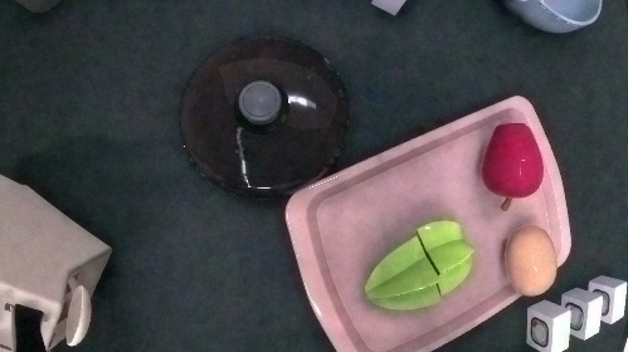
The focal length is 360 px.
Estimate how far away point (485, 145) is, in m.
0.24
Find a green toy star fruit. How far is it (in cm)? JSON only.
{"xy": [418, 267], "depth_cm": 20.0}
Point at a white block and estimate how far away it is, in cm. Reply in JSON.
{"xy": [578, 303], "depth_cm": 21.3}
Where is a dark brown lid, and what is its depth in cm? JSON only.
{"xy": [268, 150], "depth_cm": 22.2}
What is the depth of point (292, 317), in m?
0.23
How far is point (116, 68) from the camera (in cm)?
24.1
